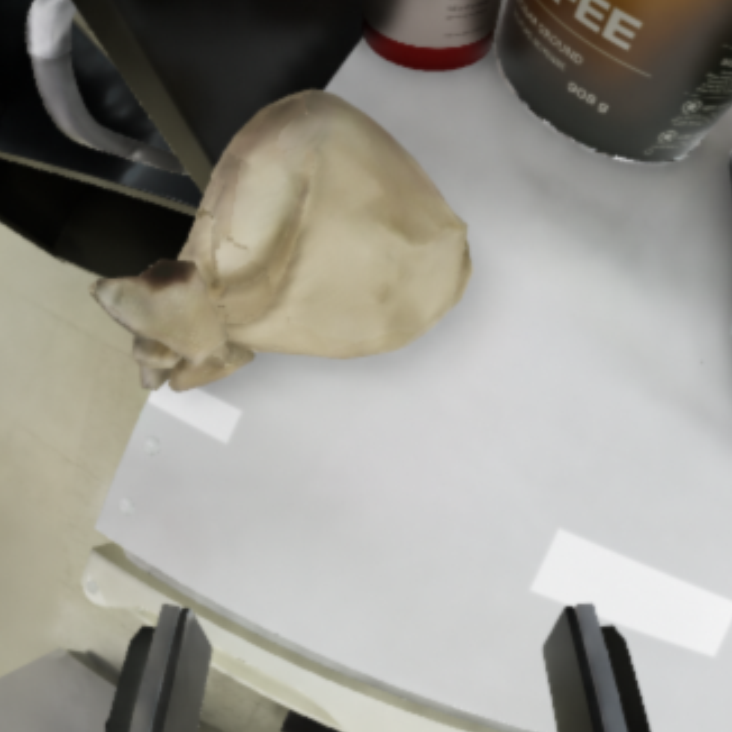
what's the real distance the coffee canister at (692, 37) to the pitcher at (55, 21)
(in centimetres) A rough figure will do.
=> Best guess: 30 cm.
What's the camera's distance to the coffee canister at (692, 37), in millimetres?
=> Close to 156 mm.
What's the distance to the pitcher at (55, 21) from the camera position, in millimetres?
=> About 173 mm from the camera.
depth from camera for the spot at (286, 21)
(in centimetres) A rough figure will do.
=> Maybe 23 cm.
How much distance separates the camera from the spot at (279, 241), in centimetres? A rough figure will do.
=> It's 20 cm away.
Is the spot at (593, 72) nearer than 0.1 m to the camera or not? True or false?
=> false
